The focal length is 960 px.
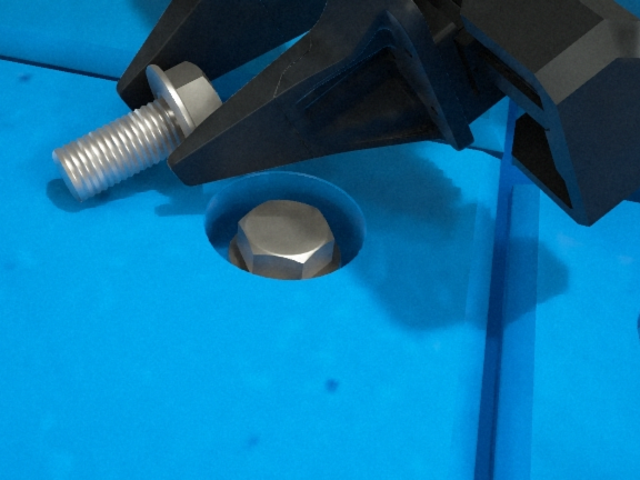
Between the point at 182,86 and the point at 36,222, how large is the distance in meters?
0.054

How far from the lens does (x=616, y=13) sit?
0.200m

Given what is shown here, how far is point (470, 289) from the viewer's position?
0.849 ft

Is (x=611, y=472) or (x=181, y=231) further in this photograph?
(x=181, y=231)

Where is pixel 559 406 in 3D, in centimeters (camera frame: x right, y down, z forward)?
(5.7, 4.0, 23.1)

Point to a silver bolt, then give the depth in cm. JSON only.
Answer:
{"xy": [83, 163], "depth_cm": 25.9}

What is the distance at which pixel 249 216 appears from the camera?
0.273m

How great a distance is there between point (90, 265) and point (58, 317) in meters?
0.019

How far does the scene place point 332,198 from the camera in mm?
288

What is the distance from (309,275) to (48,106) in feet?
0.332

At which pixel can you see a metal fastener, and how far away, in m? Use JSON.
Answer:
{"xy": [168, 89], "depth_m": 0.257}

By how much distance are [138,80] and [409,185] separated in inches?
3.34

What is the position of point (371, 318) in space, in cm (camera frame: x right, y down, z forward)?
(1.3, 2.0, 24.6)

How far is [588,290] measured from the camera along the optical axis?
0.262 metres

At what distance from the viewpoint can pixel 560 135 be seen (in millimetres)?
207

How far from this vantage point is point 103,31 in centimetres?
33.7

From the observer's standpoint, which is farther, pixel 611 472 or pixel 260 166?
pixel 260 166

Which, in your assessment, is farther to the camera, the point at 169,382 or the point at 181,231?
the point at 181,231

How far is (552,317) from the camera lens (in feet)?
0.829
